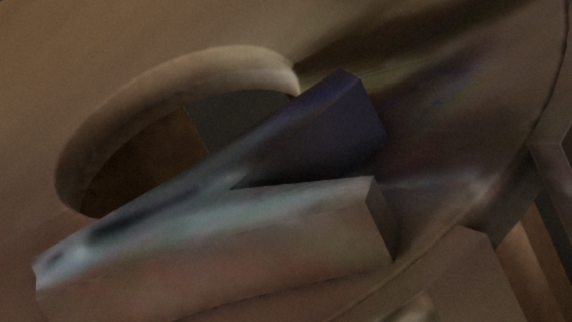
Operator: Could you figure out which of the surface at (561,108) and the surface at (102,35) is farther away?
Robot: surface at (102,35)
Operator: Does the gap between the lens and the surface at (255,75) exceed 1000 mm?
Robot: No.
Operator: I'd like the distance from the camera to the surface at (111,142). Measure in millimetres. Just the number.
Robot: 652
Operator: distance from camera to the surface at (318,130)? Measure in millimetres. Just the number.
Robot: 580
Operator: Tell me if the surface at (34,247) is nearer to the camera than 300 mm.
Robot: No.
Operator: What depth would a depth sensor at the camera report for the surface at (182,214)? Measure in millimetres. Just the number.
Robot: 571
